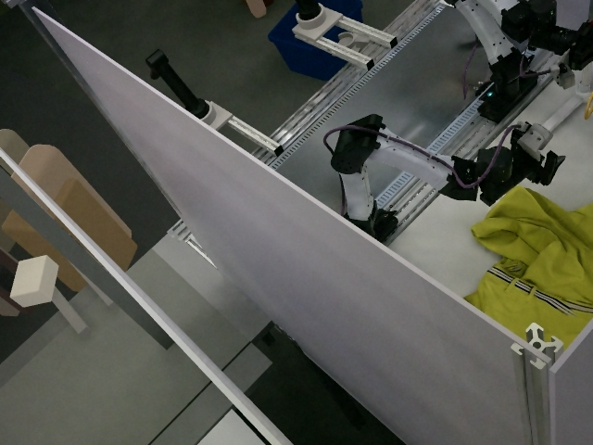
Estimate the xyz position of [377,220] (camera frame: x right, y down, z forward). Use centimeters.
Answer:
(21.8, -0.6, 179.0)

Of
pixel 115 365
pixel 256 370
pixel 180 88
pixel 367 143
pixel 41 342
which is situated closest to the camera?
pixel 367 143

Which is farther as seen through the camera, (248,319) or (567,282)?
(248,319)

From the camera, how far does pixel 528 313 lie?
57.75 inches

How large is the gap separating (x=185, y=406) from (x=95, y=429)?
0.831 feet

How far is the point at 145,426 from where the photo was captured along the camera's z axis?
168.1cm

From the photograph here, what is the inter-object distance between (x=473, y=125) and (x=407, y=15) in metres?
0.585

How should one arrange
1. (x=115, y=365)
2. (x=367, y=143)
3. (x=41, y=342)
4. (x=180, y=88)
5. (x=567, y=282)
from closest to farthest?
(x=367, y=143) < (x=567, y=282) < (x=115, y=365) < (x=41, y=342) < (x=180, y=88)

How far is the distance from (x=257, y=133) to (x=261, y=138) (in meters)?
0.027

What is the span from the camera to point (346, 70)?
2219 millimetres

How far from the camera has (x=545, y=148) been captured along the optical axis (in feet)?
5.873

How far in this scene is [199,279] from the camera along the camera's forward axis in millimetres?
1905

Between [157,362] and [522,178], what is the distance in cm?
103.7

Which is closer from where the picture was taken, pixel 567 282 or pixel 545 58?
pixel 567 282

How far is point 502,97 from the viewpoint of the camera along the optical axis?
1889 mm

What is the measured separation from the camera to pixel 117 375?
179.7 centimetres

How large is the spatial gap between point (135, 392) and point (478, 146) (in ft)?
3.766

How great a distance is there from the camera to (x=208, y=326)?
1796mm

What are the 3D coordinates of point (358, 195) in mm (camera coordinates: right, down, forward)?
(145, -64, 1563)

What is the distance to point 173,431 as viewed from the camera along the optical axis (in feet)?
5.411

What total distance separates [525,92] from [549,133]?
2.026ft

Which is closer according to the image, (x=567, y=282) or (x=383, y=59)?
(x=567, y=282)

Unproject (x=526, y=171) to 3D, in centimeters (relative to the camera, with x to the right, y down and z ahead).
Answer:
(48.9, -10.9, 141.4)
